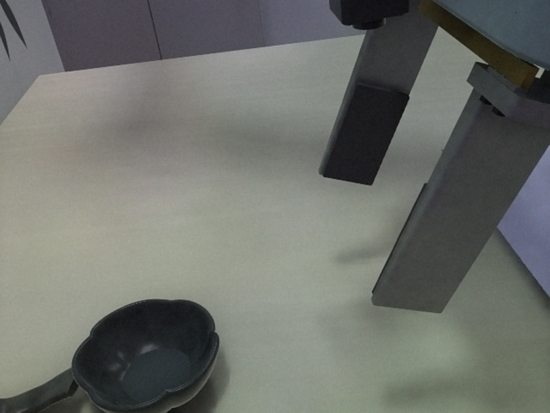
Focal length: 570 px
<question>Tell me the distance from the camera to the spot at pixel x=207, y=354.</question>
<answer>27.1cm</answer>
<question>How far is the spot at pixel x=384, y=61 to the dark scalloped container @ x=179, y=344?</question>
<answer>17.0cm</answer>
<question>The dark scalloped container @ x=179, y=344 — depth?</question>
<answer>28.7cm</answer>
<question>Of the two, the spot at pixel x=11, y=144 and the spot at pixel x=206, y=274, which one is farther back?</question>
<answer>the spot at pixel x=11, y=144</answer>
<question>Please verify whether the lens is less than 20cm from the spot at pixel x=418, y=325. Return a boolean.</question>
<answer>false</answer>
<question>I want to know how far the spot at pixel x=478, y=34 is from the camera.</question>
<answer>17.3cm</answer>
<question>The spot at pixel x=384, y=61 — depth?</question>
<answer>26.8cm</answer>
